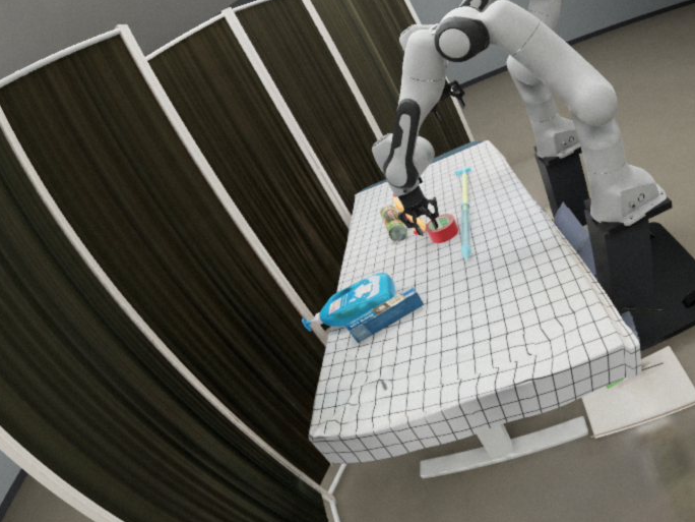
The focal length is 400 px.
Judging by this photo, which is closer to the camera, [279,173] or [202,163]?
[202,163]

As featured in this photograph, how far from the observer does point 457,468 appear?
121.3cm

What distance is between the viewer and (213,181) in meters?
1.19

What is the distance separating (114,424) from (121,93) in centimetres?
86.7

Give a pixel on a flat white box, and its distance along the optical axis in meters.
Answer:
(655, 385), 0.993 meters

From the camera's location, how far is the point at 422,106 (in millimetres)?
892

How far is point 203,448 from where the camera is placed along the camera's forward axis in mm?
873

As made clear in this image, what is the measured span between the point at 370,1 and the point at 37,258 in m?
1.96

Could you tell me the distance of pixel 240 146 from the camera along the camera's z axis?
5.501 ft

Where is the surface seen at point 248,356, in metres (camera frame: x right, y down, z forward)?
(-0.313, 0.305, 1.211)

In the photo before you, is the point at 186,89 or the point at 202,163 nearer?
the point at 202,163

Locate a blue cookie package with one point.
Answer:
(380, 319)

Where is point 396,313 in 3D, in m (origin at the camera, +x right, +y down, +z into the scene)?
(0.129, 0.140, 1.032)

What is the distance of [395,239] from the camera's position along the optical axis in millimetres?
1374

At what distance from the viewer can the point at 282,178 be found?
1796 millimetres

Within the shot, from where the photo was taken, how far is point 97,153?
881 mm

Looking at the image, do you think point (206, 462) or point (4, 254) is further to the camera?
point (206, 462)

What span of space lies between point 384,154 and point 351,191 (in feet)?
2.95

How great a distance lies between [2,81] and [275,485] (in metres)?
1.34
